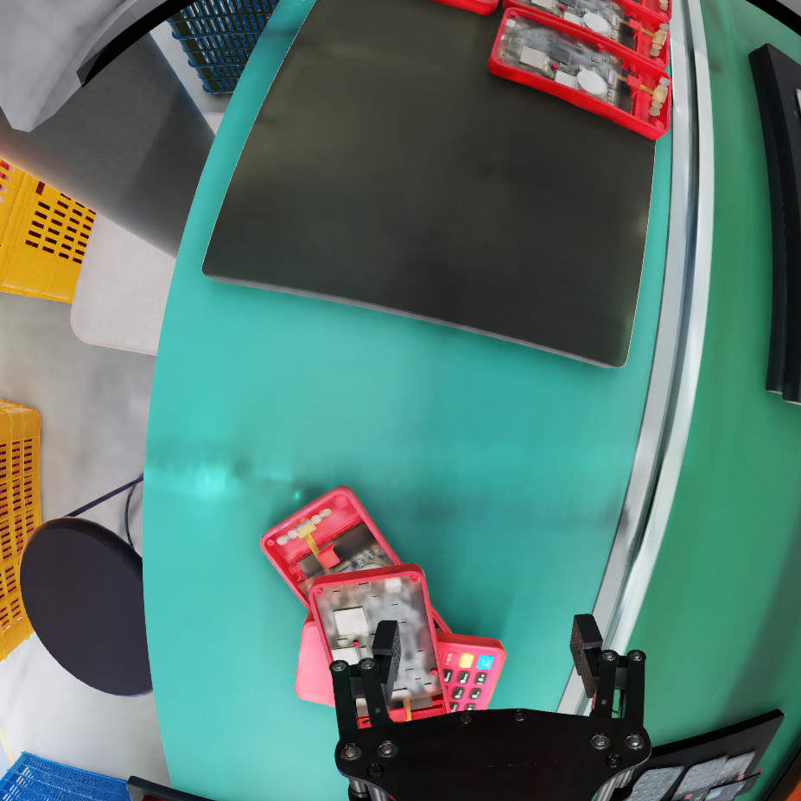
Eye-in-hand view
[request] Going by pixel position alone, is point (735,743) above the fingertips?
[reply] no
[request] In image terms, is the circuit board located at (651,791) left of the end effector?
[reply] no
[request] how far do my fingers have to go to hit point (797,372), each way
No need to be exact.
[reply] right: 24 cm / up: 10 cm / forward: 14 cm
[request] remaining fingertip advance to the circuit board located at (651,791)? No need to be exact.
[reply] 8 cm
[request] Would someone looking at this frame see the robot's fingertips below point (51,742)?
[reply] no
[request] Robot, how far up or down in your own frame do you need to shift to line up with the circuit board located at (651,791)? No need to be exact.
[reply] down: 30 cm
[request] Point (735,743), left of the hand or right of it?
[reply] right
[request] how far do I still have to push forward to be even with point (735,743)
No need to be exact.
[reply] 11 cm
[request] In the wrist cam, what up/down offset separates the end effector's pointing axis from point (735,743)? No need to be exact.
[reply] down: 28 cm
